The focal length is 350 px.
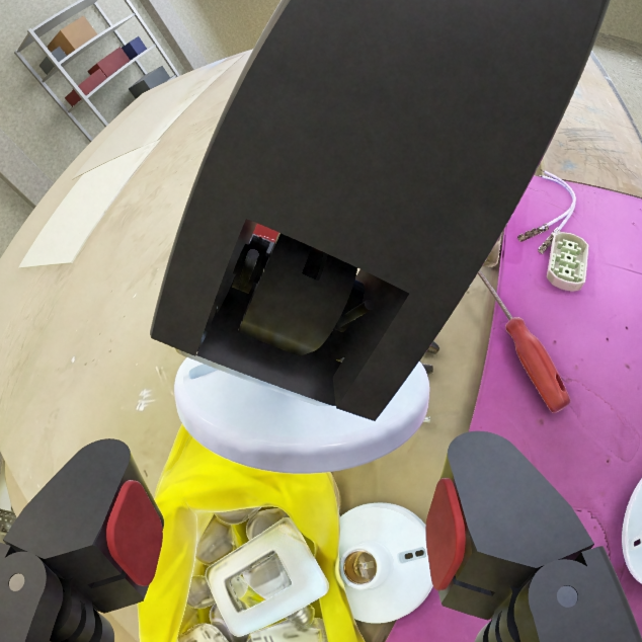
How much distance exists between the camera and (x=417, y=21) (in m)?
0.030

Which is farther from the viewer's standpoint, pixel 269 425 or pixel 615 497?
pixel 615 497

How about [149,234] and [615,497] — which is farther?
[149,234]

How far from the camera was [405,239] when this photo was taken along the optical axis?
43mm

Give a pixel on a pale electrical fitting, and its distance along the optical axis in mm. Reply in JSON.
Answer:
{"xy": [563, 265], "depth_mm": 318}

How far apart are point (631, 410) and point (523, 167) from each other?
34.3 centimetres

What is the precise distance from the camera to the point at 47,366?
0.591m

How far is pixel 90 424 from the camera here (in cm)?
46.0

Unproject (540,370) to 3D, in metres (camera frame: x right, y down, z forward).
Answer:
(0.192, 0.040, 0.261)

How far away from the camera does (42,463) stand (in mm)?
460

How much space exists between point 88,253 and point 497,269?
2.971 ft

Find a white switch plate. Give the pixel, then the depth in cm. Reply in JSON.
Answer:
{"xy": [294, 548], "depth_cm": 23.0}

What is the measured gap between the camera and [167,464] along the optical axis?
0.233 metres

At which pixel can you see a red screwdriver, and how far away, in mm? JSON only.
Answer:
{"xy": [556, 394], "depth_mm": 246}

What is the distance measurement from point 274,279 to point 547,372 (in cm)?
29.1

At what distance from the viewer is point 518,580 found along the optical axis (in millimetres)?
61

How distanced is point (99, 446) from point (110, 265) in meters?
0.708

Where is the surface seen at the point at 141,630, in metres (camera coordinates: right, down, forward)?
(-0.138, 0.237, 0.166)

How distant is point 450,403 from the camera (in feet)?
1.041

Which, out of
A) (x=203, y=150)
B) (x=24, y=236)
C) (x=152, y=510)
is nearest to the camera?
(x=152, y=510)
